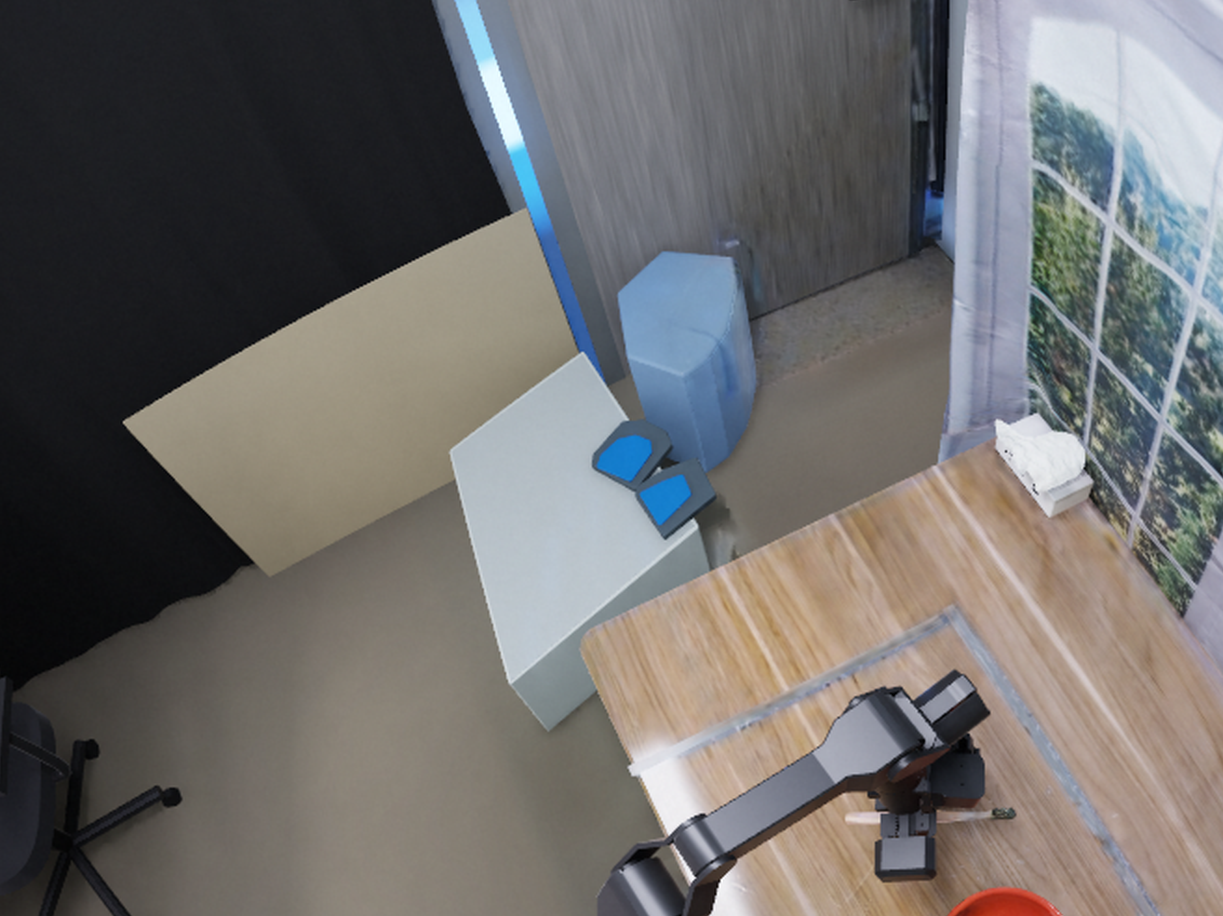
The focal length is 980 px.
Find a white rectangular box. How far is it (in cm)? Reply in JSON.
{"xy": [566, 492], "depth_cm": 217.4}
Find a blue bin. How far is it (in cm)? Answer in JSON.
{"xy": [693, 403], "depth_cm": 224.2}
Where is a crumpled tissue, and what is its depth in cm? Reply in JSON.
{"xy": [1048, 458], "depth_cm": 126.2}
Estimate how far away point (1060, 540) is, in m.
1.284
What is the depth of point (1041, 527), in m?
1.298
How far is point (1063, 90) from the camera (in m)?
0.874
